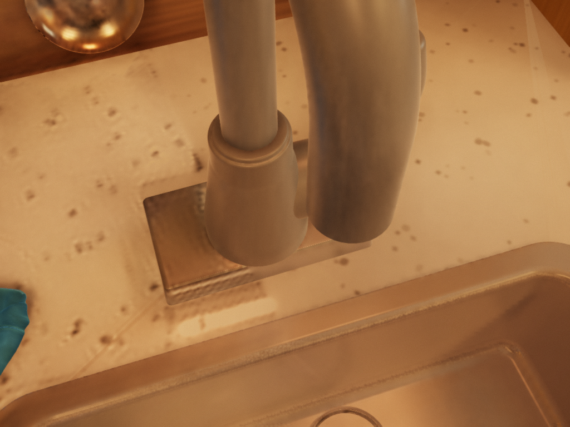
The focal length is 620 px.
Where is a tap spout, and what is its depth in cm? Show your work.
Position in the image: (370, 167)
Edges: (308, 122), (419, 113)
Apparent span = √((419 − 308)² + (122 − 113)²) = 111 px
True span ≈ 1.9 cm
Depth = focal length × true span / apparent span = 620 × 1.9 / 111 = 10.6 cm
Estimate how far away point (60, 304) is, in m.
0.258
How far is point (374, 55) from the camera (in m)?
0.092
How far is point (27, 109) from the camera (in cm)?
31.5
